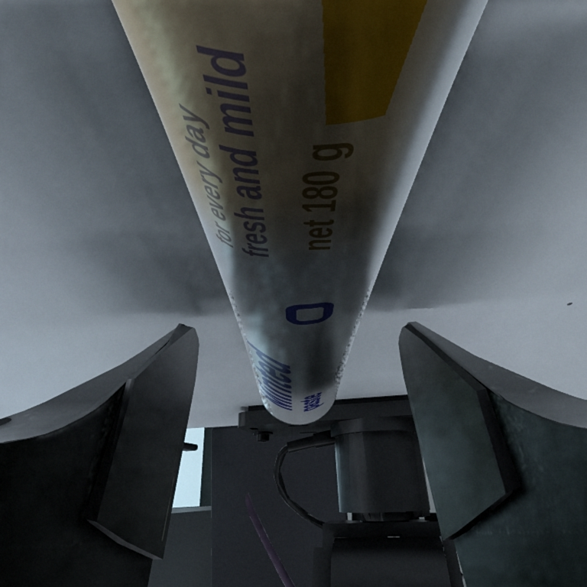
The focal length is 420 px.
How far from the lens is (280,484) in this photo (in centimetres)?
31.9

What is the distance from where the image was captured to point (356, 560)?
249 millimetres

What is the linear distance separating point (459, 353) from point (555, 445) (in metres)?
0.043

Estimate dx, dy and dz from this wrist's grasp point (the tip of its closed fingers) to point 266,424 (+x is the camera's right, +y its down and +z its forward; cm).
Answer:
(-2.0, 8.5, 16.2)

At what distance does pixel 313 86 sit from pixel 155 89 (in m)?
0.020

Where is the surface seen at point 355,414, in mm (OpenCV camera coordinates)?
(43, 84, 292)

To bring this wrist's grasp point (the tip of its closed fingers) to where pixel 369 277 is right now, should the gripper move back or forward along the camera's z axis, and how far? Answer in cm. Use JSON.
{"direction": "back", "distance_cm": 5.9}

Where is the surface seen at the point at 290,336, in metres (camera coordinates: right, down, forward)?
(-0.001, 0.010, 0.093)

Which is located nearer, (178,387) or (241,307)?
(241,307)

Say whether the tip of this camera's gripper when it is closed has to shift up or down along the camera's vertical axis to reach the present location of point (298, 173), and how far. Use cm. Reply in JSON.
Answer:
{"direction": "up", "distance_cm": 2.5}

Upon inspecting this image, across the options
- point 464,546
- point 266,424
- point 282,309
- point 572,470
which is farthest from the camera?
point 266,424

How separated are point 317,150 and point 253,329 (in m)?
0.056

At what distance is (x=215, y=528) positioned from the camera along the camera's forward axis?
131.3 centimetres

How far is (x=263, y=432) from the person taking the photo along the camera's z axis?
328mm

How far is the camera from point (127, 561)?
0.095 meters

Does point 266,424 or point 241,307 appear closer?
point 241,307

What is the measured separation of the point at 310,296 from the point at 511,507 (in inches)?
2.21

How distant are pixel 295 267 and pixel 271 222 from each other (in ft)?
0.039

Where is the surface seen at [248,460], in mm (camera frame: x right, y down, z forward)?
(-142, 531, 1340)

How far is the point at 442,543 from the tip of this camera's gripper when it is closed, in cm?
20.7

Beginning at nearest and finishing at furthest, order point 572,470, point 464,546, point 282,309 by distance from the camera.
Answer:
point 572,470, point 282,309, point 464,546

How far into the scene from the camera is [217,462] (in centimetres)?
137.5

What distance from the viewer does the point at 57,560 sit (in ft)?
0.222

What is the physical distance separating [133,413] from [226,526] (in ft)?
4.619

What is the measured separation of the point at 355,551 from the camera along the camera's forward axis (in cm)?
25.5

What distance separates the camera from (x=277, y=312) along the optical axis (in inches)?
3.33

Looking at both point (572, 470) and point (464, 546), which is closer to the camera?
point (572, 470)
